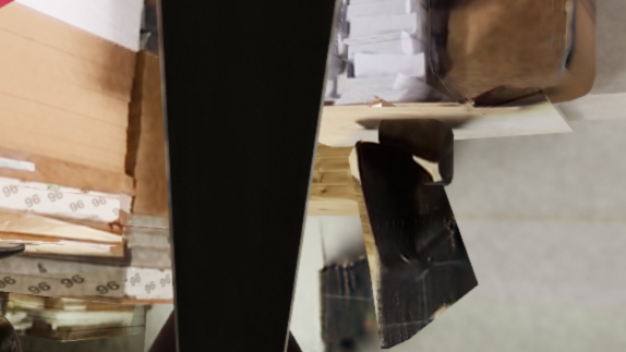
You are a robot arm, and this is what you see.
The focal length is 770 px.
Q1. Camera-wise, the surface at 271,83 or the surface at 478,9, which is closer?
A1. The surface at 271,83

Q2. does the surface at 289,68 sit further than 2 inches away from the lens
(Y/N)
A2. N

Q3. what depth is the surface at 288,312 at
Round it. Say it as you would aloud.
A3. Two inches

